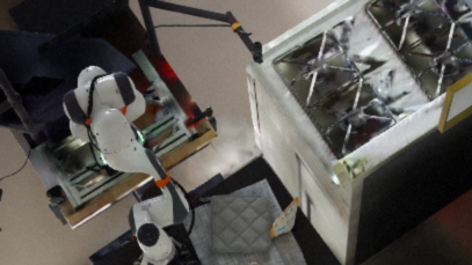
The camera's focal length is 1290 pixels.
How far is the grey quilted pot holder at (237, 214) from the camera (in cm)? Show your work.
Actual size ≈ 21.1 cm
Edges: (210, 223), (271, 223)
Size in pixels = 271 − 210 = 61 px
Depth = focal length × actual size / size in pixels = 1290 × 21.1 / 61 = 446.2 cm
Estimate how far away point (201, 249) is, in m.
4.43
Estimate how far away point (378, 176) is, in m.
4.15
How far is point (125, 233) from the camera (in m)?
5.10
